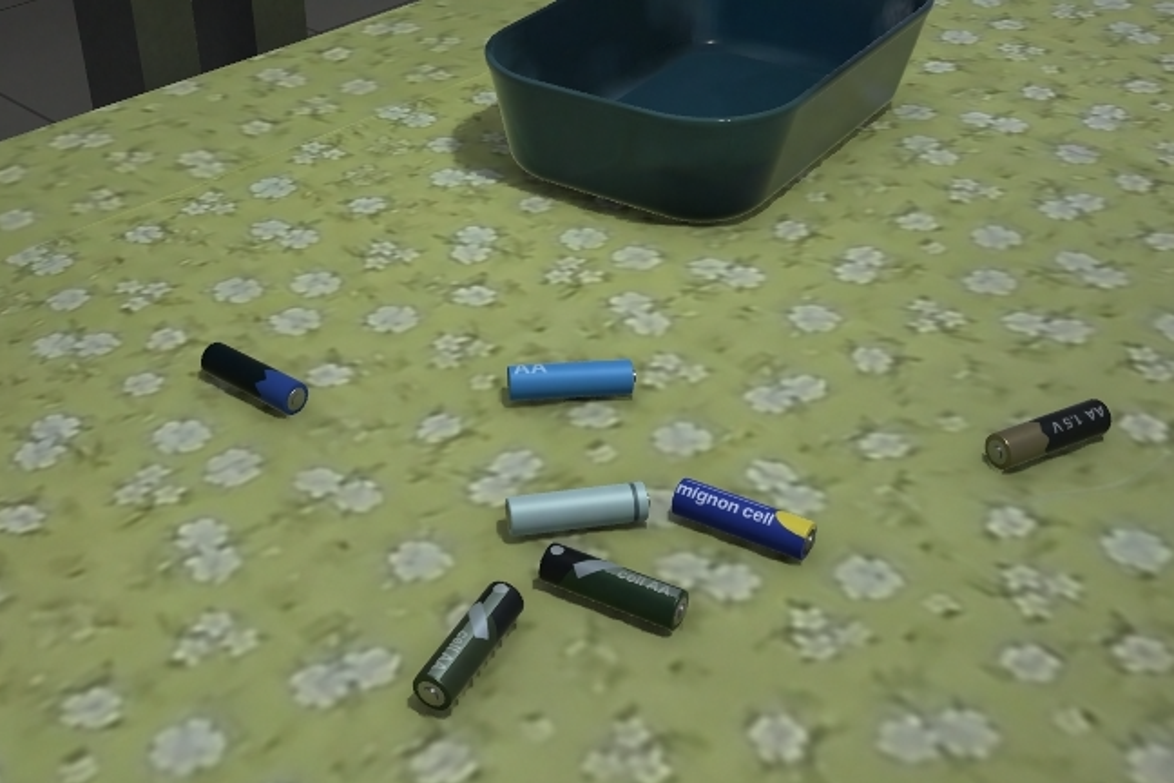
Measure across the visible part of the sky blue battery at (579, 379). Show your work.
Physical span ~ 5.0 cm
Endpoints: (507, 383), (635, 376)
Span in the image = sqrt((635 - 507)**2 + (383 - 376)**2) = 128 px
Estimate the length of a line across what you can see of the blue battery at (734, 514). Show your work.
Physical span ~ 5.1 cm
Endpoints: (674, 493), (814, 543)
Span in the image = sqrt((814 - 674)**2 + (543 - 493)**2) = 149 px
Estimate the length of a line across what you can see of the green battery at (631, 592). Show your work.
Physical span ~ 5.1 cm
Endpoints: (541, 559), (686, 613)
Span in the image = sqrt((686 - 541)**2 + (613 - 559)**2) = 155 px
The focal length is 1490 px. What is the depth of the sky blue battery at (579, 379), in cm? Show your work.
Distance = focal length * physical span / span in the image = 1490 * 5.0 / 128 = 58.2 cm
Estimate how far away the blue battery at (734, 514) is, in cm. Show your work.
Distance = focal length * physical span / span in the image = 1490 * 5.1 / 149 = 51.0 cm
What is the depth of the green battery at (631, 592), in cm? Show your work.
Distance = focal length * physical span / span in the image = 1490 * 5.1 / 155 = 49.0 cm
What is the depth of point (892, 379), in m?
0.60
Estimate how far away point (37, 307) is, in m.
0.66
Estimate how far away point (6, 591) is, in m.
0.50
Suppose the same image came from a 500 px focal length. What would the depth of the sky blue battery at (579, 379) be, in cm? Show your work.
Distance = focal length * physical span / span in the image = 500 * 5.0 / 128 = 19.5 cm
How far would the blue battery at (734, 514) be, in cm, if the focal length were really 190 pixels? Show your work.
Distance = focal length * physical span / span in the image = 190 * 5.1 / 149 = 6.5 cm
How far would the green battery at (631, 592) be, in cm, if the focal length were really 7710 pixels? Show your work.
Distance = focal length * physical span / span in the image = 7710 * 5.1 / 155 = 253.7 cm
